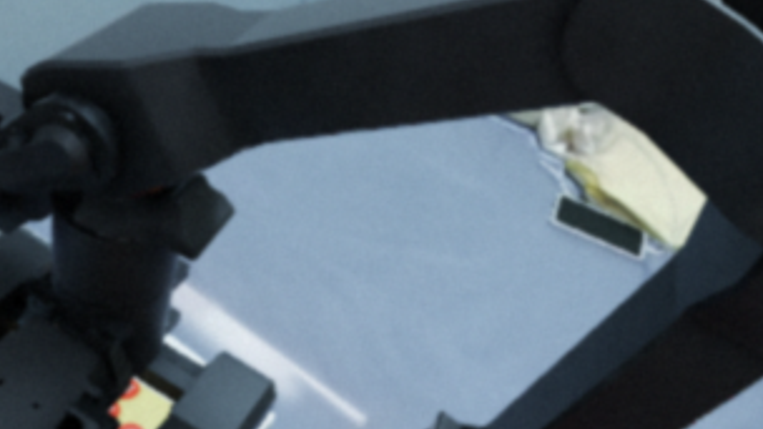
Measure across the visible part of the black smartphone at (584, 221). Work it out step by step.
Real size ≈ 17.4 cm
Endpoints: (552, 208), (644, 246)
Apparent size = sqrt((644 - 552)^2 + (246 - 208)^2) = 100 px
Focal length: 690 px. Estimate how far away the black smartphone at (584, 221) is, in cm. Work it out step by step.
Depth = focal length * real size / apparent size = 690 * 17.4 / 100 = 120.1 cm
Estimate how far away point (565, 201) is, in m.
1.234
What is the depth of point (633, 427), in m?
0.254
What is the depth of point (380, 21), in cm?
19.7
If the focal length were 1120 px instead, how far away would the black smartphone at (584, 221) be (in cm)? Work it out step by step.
Depth = focal length * real size / apparent size = 1120 * 17.4 / 100 = 194.9 cm
